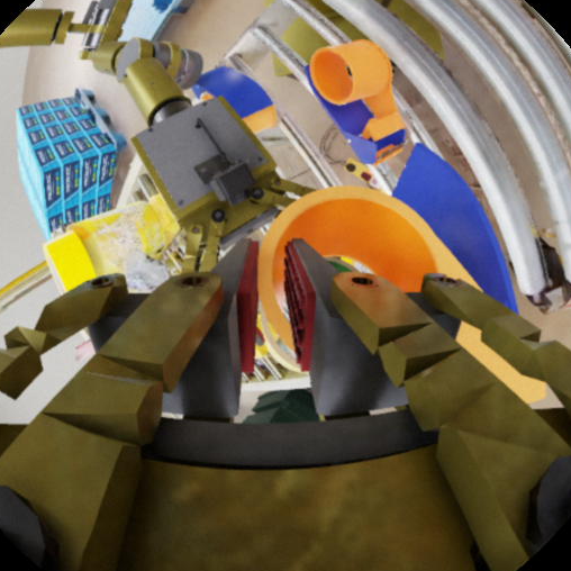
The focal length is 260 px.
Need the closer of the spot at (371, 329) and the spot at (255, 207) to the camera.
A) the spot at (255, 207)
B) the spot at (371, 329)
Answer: B
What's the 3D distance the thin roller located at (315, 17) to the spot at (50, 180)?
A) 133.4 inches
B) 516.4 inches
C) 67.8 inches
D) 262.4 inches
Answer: C
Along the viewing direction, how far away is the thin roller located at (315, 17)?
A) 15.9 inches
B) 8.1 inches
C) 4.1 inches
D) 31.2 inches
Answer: B
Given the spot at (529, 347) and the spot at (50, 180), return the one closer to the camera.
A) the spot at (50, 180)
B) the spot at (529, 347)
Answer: B
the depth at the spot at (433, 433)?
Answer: 0.8 inches.
